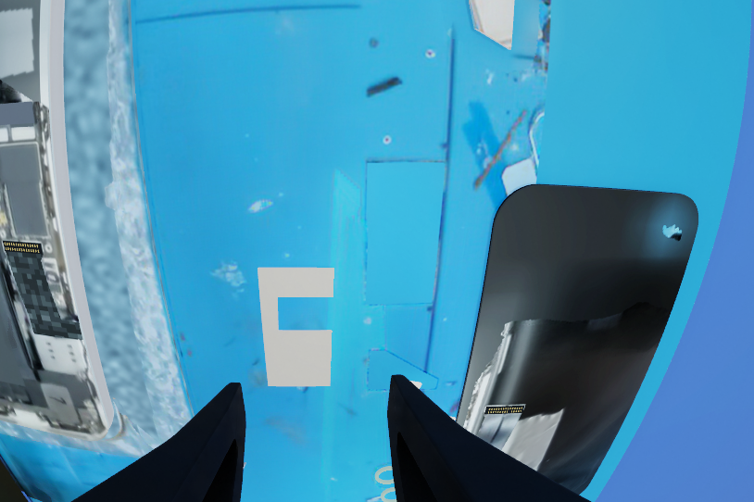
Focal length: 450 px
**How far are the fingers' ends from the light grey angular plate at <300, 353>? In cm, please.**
1.5 cm

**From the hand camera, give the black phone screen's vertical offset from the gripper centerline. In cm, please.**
0.3 cm up

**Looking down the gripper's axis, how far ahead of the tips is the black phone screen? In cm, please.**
1.3 cm

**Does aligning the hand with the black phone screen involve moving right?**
yes

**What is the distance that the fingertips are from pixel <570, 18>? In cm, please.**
11.5 cm

